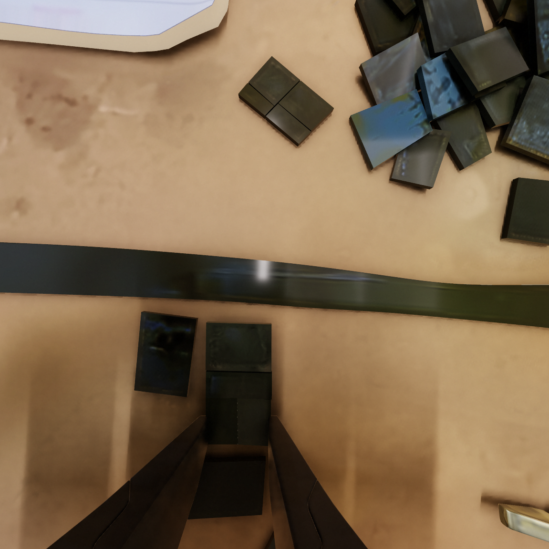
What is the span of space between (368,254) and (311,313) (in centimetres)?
4.0

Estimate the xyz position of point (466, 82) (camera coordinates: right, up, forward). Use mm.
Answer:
(85, 87, 87)

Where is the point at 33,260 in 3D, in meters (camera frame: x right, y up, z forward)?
(-0.114, 0.007, 0.083)

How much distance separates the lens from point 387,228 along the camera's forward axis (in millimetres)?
97

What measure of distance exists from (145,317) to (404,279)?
0.405 ft

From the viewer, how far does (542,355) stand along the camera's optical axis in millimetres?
105

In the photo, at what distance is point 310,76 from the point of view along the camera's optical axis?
91 mm

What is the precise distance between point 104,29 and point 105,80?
1.9cm

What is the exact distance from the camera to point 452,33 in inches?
3.50

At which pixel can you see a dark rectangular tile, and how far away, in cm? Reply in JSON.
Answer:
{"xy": [304, 103], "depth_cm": 8.9}

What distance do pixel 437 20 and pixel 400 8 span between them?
0.058 feet

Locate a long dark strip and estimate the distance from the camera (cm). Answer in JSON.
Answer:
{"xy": [25, 277], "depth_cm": 8.3}

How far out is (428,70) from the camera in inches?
3.42

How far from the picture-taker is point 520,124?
3.67 inches

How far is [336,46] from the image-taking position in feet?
0.30

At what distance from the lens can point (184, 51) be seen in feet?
0.28
